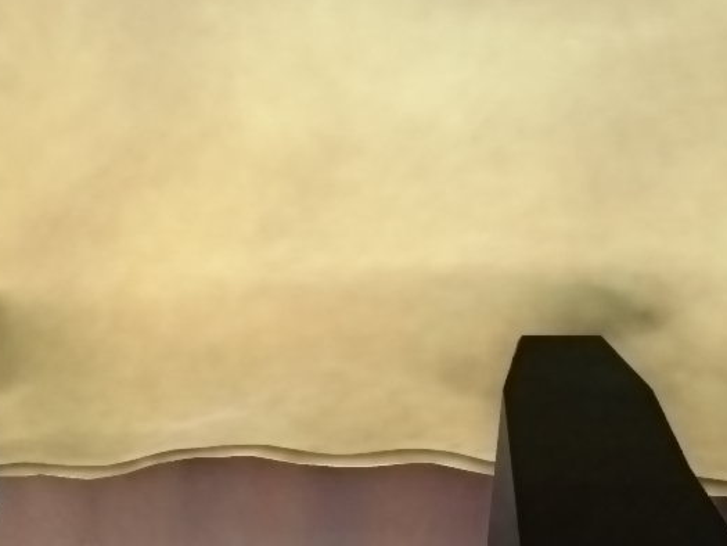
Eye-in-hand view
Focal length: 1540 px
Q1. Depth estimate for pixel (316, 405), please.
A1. 15.7 centimetres

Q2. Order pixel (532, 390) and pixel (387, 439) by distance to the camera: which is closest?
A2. pixel (532, 390)

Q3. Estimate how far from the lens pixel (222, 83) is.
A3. 13.0 centimetres

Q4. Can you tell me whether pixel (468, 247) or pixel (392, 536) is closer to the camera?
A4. pixel (468, 247)

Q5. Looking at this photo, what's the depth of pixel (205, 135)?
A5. 13.3 centimetres

